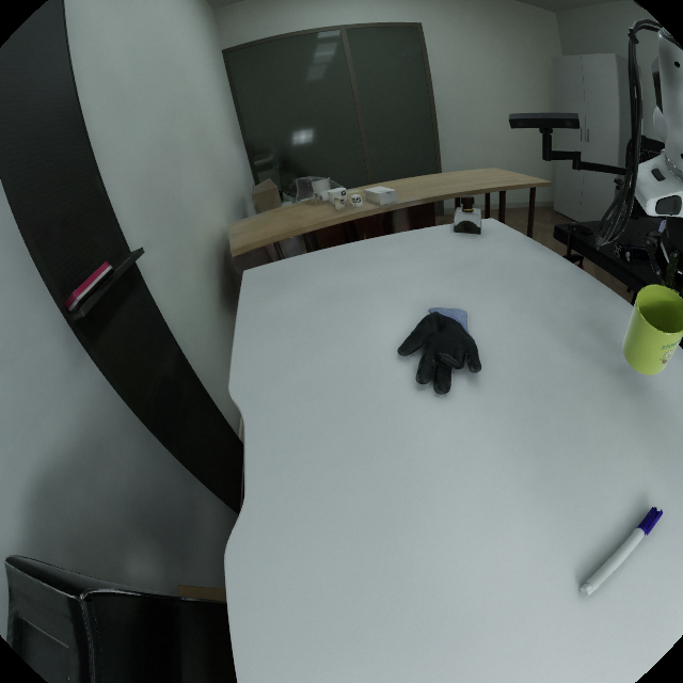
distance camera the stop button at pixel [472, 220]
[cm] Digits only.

76.5

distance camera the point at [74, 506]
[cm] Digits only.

33.1

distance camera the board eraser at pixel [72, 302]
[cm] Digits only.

41.8

